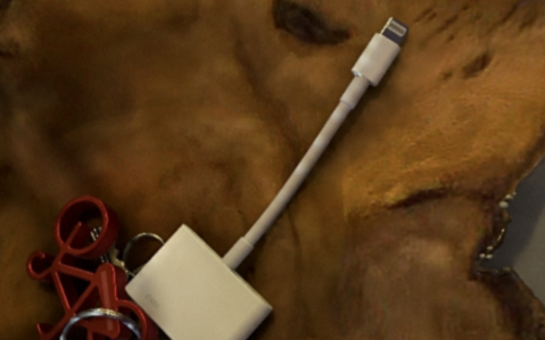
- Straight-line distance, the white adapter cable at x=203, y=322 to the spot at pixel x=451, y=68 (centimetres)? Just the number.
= 10.2
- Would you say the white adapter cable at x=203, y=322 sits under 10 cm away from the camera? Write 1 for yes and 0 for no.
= 0
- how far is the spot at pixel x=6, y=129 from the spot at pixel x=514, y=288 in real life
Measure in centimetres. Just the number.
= 15.4
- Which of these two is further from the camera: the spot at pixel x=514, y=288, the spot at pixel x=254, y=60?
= spot at pixel x=254, y=60
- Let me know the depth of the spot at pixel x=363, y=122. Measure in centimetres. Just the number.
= 15.7
